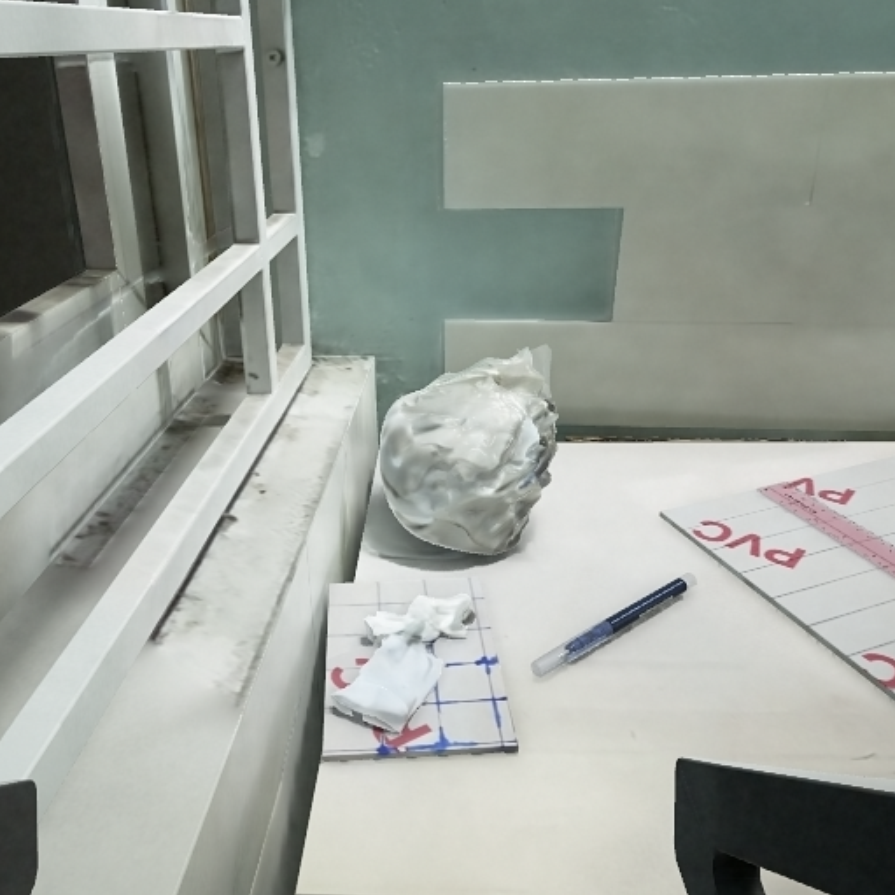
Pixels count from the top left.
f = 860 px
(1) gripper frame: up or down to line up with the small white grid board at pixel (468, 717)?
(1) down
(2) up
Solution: 1
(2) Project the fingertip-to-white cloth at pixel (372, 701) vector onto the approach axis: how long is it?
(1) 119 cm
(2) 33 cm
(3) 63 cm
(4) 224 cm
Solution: 2
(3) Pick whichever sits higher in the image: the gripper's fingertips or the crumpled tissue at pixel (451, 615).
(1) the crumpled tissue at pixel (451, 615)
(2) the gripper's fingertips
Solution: 1
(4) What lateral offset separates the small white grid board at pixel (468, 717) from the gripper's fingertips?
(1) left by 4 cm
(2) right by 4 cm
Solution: 2
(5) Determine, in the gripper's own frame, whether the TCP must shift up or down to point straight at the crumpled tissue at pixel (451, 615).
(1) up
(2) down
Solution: 2
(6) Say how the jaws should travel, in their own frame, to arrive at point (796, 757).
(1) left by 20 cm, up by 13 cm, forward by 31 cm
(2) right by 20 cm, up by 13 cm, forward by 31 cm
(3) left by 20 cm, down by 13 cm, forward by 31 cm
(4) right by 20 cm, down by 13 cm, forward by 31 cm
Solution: 4
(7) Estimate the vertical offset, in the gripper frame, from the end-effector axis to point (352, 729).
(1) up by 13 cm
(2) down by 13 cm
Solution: 2
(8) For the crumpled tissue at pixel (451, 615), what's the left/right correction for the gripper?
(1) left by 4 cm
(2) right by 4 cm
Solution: 2
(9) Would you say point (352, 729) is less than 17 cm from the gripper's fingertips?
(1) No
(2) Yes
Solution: 1
